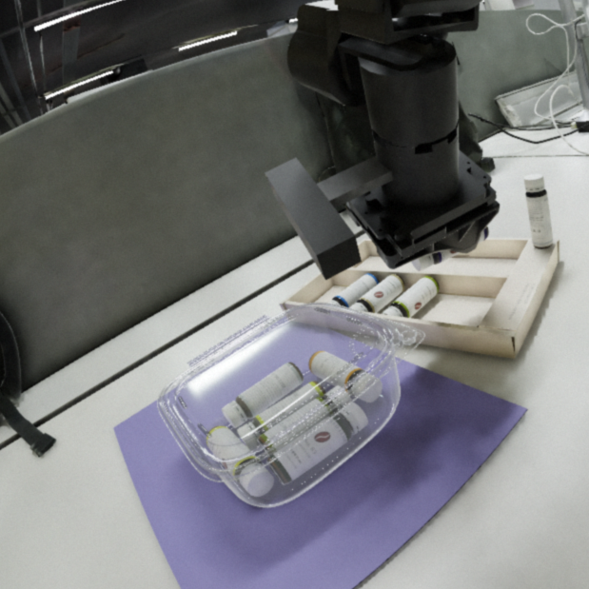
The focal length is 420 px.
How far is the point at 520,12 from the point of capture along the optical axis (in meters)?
1.156

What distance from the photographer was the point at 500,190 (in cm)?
67.9

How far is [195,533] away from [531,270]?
14.68 inches

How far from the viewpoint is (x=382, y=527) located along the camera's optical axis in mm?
227

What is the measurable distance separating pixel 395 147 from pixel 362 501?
22.4 centimetres

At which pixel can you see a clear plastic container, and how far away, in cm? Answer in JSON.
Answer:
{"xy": [301, 412], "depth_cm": 25.7}

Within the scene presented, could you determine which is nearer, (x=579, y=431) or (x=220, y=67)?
(x=579, y=431)

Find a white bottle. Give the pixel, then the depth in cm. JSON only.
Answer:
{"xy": [408, 300], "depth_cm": 41.5}

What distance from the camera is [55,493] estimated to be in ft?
1.166

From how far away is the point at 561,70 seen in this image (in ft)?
4.438

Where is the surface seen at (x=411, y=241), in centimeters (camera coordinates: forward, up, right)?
(26.6, 3.4, 7.6)

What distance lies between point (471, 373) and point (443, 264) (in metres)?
0.215

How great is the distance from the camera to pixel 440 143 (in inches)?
9.10

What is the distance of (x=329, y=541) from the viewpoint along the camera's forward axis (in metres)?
0.230

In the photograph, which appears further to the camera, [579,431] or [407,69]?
[579,431]

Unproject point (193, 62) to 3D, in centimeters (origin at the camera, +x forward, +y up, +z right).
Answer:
(68.1, 42.2, -18.7)

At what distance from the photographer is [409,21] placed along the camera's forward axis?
193 millimetres

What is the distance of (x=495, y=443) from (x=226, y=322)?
416 mm

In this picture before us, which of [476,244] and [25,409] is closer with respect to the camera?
[476,244]

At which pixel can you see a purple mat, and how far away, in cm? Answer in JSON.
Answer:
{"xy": [245, 575], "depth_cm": 22.5}
